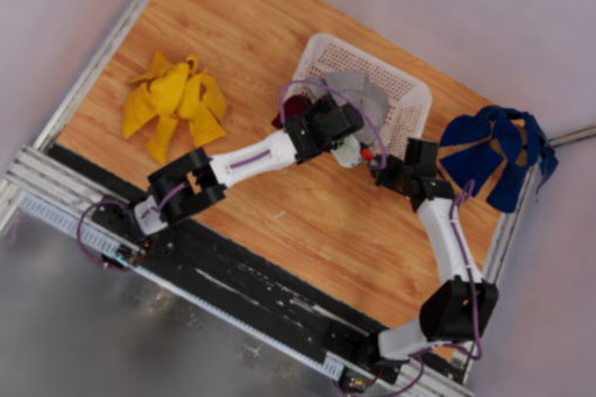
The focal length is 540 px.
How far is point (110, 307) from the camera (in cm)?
119.1
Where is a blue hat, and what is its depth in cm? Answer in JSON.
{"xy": [480, 167], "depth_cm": 127.8}
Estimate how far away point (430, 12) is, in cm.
135.0
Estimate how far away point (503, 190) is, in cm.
127.7
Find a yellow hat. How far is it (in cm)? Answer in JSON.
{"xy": [135, 114], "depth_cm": 124.4}
